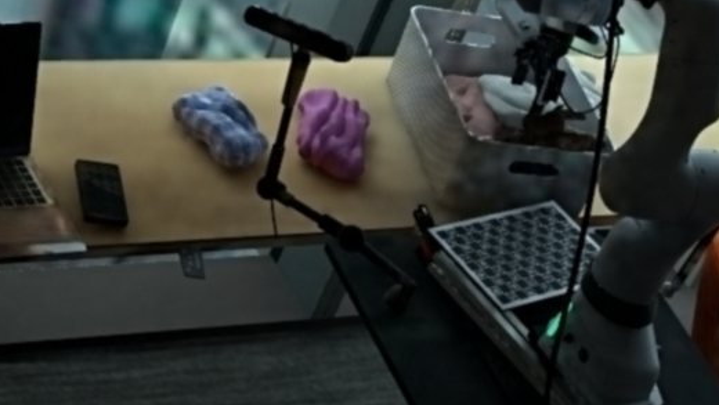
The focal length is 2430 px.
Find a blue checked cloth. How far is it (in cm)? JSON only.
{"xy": [228, 127], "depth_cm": 403.3}
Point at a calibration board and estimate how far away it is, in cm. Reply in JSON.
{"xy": [505, 263], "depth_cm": 395.5}
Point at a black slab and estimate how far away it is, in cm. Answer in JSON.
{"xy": [97, 202], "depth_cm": 380.5}
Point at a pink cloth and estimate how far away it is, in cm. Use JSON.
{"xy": [340, 133], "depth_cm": 417.0}
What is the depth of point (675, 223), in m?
3.668
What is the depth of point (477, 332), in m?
3.862
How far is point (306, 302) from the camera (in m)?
4.974
